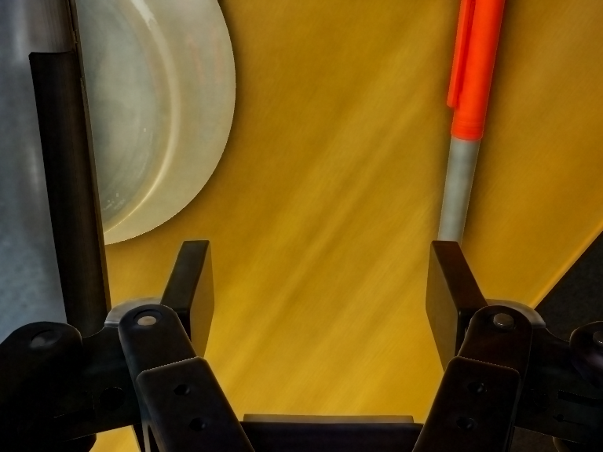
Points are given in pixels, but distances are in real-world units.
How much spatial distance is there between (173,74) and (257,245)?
9.1cm

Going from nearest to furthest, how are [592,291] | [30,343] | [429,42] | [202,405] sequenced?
[202,405] → [30,343] → [429,42] → [592,291]

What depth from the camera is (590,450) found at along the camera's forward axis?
134mm

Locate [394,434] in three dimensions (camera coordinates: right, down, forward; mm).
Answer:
(15, 34, 109)

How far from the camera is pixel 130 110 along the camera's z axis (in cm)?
21.0

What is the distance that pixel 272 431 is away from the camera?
0.109 metres

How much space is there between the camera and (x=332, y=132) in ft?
0.892

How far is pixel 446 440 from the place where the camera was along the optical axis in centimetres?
9.9

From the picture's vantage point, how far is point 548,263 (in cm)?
29.8

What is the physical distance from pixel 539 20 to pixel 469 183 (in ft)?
0.218

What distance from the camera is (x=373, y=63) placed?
10.24 inches

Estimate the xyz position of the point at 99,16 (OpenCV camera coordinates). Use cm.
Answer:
(-6.0, -6.2, 20.0)

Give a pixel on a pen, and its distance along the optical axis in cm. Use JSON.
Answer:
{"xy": [467, 157], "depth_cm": 26.4}

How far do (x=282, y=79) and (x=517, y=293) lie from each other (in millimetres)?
143

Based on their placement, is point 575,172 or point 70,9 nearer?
point 70,9

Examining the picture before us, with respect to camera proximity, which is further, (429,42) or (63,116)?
(429,42)

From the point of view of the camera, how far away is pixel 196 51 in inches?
9.53

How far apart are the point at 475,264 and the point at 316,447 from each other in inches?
8.13
